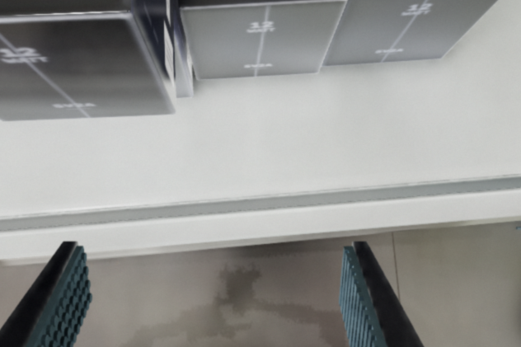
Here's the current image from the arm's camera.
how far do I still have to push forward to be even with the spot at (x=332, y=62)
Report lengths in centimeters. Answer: Approximately 16.8 centimeters.
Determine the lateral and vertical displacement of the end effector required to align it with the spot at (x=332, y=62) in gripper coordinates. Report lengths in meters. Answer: Right 0.062 meters; up 0.030 meters.
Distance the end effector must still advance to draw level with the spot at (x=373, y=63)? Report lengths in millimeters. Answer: Approximately 175 millimeters.
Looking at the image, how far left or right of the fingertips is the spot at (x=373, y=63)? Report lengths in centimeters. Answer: Right 8.7 centimeters.
